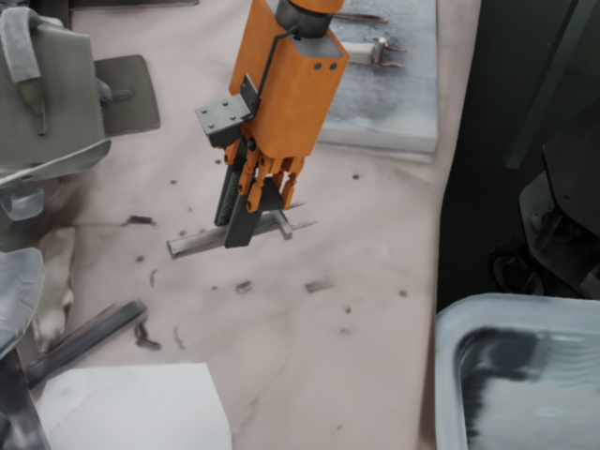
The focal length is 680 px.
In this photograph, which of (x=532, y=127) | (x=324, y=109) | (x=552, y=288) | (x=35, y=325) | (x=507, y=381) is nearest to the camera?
(x=324, y=109)

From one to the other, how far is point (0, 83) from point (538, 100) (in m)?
1.23

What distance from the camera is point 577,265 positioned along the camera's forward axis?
4.048 ft

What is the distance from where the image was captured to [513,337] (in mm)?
717

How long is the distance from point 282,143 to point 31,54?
0.966 ft

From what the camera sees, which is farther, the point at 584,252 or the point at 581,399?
the point at 584,252

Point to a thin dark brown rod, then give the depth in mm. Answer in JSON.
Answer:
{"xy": [348, 15], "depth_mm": 801}

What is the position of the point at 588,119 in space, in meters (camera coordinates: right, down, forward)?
(0.537, -0.196, 1.263)

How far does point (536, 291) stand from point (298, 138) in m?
1.10

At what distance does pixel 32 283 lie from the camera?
54.5cm

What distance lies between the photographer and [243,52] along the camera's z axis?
48.0cm

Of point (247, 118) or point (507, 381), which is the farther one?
point (507, 381)

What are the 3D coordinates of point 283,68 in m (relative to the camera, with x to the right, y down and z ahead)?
(-0.010, -0.099, 0.431)

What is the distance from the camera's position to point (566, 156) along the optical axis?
3.948 feet

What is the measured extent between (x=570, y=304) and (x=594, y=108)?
0.69 meters

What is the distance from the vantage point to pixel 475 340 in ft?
2.31

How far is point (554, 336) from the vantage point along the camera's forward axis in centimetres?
71.2

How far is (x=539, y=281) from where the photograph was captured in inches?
54.82
